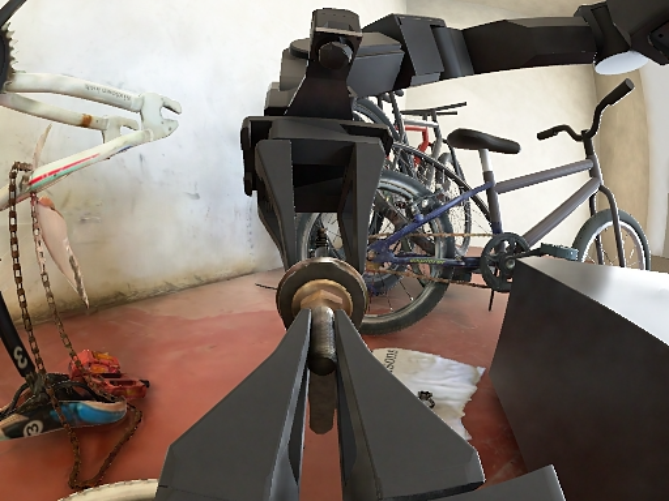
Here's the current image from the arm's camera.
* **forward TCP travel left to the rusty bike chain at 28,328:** 0.04 meters
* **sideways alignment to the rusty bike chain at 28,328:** Left: 0.32 meters
